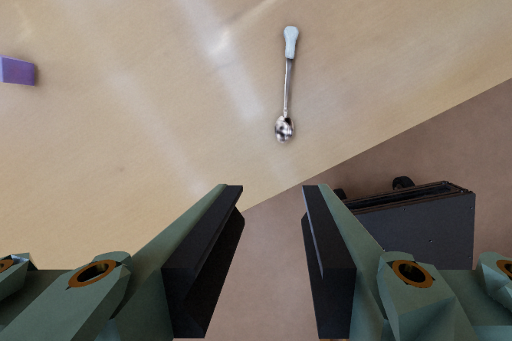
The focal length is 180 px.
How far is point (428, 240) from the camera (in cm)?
73.8
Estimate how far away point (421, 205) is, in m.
0.70
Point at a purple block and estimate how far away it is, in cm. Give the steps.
Location: (21, 75)
Opposite edges: (9, 82), (14, 57)
Apparent span = sqrt((14 - 9)^2 + (82 - 57)^2) = 25 px
Actual span ≈ 3.2 cm
Depth = focal length * actual span / apparent span = 180 * 3.2 / 25 = 23.0 cm
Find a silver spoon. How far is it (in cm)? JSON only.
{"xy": [282, 127], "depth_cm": 26.4}
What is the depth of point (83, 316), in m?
0.03
